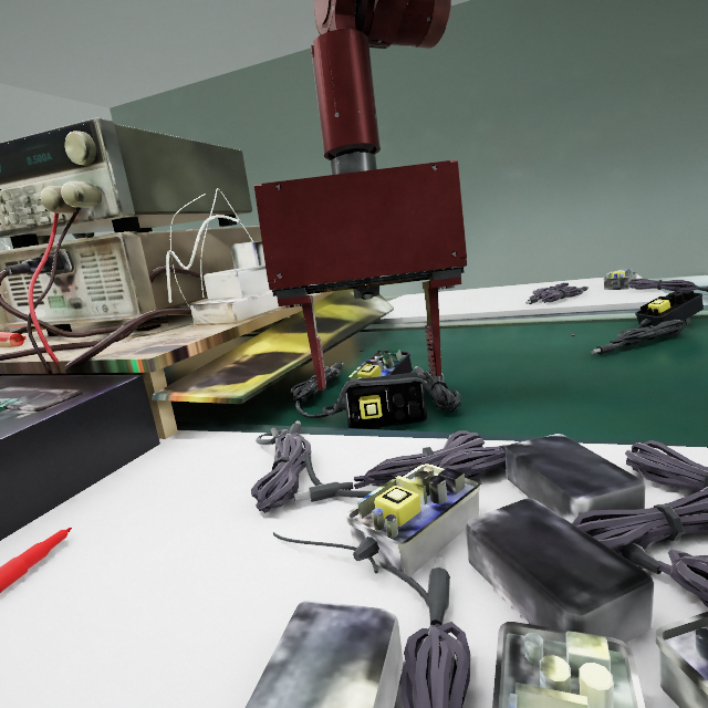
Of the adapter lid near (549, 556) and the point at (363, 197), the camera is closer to the adapter lid near (549, 556).
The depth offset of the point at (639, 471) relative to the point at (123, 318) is -24.3 centimeters.
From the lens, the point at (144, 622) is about 22.2 centimeters away.
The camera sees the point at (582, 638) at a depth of 15.3 centimeters.
